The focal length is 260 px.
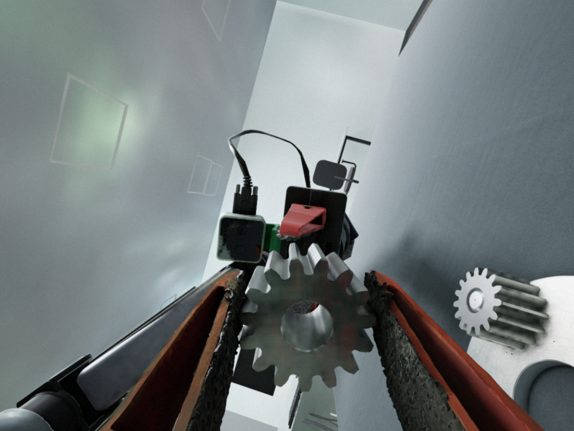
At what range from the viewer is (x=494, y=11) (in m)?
0.32

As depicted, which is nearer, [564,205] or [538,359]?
[538,359]

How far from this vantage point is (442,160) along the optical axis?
1.109 feet

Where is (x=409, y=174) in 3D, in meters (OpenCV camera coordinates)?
(0.206, -0.068, 0.447)

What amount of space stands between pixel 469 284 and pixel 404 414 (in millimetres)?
142

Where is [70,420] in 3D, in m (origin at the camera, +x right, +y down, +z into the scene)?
(-0.323, 0.306, 0.392)

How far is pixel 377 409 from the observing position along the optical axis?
1.037 feet

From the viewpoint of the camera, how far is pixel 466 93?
1.075 ft

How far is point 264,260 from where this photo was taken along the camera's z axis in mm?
554

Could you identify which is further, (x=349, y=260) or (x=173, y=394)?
(x=349, y=260)

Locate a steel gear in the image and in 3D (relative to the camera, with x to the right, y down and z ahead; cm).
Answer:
(503, 291), at (11.9, 4.2, 14.6)

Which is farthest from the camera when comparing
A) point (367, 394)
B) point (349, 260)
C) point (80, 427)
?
point (349, 260)

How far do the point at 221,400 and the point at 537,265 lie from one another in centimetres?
20.1

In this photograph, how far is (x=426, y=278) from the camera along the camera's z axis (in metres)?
0.29

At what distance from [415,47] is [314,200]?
2.265ft

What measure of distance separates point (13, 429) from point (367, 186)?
80.6 centimetres

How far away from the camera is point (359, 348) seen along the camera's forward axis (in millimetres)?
79

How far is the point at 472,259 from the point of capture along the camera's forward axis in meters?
0.23
